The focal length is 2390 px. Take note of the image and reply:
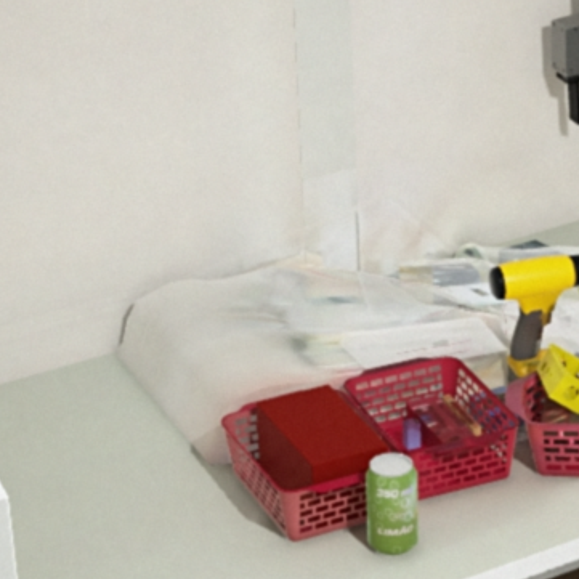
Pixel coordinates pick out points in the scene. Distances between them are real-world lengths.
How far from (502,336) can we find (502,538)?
48.2cm

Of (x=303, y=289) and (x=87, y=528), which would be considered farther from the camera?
(x=303, y=289)

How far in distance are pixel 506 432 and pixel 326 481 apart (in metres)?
0.262

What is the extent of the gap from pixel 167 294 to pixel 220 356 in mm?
203

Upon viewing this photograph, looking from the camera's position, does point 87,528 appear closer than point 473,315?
Yes

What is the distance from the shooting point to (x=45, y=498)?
128.47 inches

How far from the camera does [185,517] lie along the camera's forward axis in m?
3.203

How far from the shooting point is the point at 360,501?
3141mm

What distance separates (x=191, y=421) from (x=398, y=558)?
445 millimetres

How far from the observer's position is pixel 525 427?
337.1cm

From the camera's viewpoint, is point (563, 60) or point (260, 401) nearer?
point (260, 401)

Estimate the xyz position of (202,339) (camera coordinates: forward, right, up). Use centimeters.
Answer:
(345.9, -12.5, -7.2)

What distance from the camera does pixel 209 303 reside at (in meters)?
3.546

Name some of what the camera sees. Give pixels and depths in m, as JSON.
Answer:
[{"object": "yellow box", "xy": [562, 377], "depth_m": 3.242}, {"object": "red basket", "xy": [432, 481], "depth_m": 3.248}]

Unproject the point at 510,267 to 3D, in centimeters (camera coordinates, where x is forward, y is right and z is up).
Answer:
(335.4, 31.1, 3.2)

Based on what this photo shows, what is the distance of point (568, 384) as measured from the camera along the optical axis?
3245 mm

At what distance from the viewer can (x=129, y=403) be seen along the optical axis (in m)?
3.486

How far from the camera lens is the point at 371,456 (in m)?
3.134
